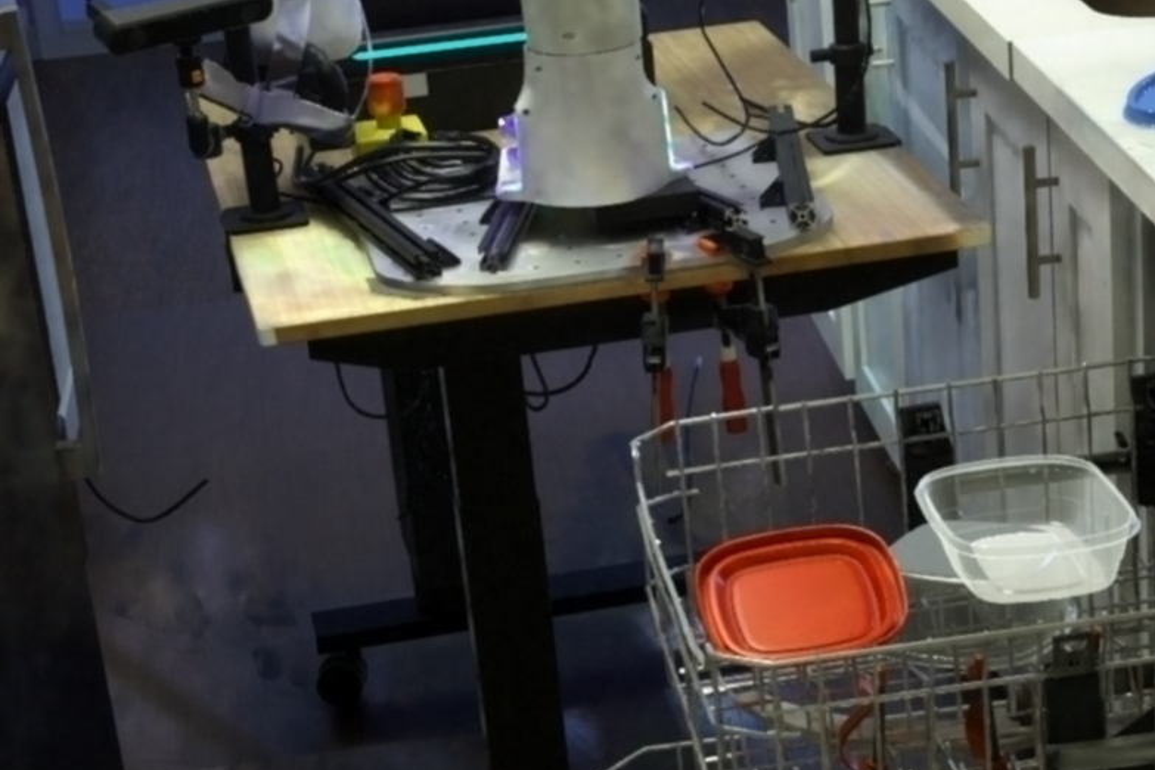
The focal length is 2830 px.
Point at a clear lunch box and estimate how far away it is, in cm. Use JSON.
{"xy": [1089, 550], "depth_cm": 221.3}
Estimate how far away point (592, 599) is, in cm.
361.0
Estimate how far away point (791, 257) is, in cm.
266.0
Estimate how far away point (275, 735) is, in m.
3.562
